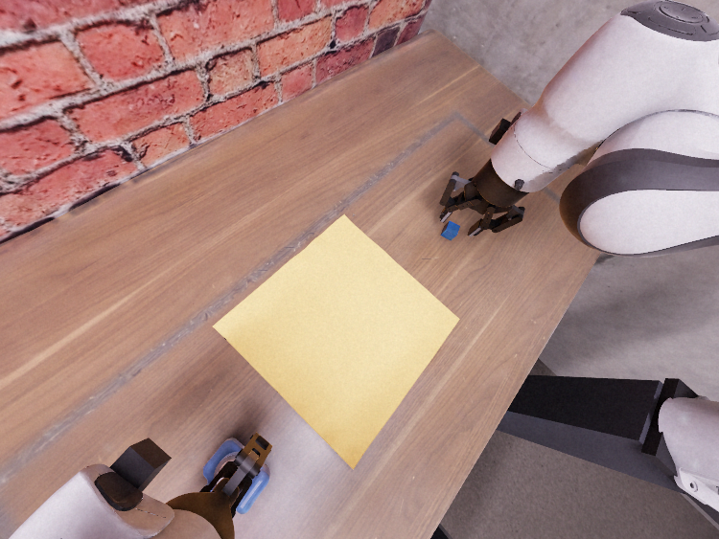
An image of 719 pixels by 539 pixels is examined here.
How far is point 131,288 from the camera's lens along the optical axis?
420mm

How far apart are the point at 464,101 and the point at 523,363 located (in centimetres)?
66.5

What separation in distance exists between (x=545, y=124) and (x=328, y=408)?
463mm

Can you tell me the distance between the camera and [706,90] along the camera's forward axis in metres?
0.22

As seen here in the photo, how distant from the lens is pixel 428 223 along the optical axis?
0.56 m

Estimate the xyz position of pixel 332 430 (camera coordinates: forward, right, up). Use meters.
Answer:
(0.402, -0.041, -0.241)

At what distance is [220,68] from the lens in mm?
446

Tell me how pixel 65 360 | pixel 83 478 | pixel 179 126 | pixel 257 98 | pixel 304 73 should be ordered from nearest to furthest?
pixel 83 478
pixel 65 360
pixel 179 126
pixel 257 98
pixel 304 73

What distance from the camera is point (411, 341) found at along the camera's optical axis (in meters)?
0.47

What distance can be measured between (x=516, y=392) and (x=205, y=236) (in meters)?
0.61

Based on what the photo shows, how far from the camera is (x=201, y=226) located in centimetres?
47.3

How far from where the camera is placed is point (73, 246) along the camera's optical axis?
42.5 cm

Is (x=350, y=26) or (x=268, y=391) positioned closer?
(x=268, y=391)

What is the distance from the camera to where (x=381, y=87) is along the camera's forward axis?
2.211ft

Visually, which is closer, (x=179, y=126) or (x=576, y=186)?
(x=576, y=186)

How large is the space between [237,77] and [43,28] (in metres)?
0.24

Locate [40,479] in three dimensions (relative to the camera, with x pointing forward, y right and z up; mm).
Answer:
(332, -391, -257)
